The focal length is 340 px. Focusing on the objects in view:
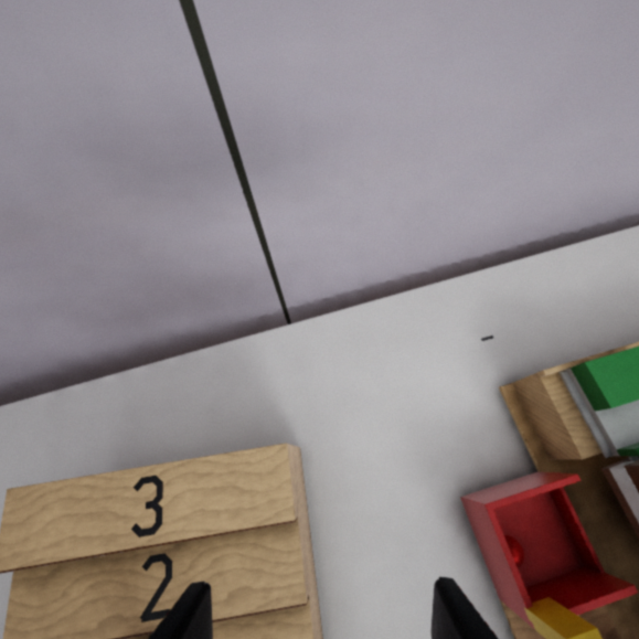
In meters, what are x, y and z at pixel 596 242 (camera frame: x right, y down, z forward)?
(0.266, -0.074, 0.322)

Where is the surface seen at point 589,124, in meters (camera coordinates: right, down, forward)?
(0.170, -0.123, 0.213)

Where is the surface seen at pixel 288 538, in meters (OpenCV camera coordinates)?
(-0.016, 0.114, 0.177)

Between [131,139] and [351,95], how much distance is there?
3.80 inches

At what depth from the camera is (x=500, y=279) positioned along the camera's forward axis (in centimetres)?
31.0

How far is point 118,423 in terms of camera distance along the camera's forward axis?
0.27 meters

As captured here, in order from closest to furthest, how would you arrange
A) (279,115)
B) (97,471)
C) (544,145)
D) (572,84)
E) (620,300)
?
1. (279,115)
2. (572,84)
3. (544,145)
4. (97,471)
5. (620,300)

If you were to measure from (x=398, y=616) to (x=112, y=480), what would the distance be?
0.20 m

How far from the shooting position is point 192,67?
127 mm

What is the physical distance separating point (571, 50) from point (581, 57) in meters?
0.01

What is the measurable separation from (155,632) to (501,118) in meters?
0.26

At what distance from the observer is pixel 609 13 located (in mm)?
151

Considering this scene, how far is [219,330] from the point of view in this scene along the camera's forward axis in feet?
1.10

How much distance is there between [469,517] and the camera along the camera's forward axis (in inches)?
9.23

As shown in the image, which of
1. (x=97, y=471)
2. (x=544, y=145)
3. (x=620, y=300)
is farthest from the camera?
(x=620, y=300)

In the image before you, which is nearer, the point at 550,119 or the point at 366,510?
the point at 550,119

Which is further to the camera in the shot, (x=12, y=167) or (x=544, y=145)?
(x=544, y=145)

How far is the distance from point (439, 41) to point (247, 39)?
8.0 cm

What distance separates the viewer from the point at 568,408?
225mm

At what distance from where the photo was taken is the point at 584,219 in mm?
335

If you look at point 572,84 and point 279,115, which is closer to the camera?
point 279,115

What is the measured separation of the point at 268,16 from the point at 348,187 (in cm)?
9.6

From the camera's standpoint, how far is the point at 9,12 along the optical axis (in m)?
0.10
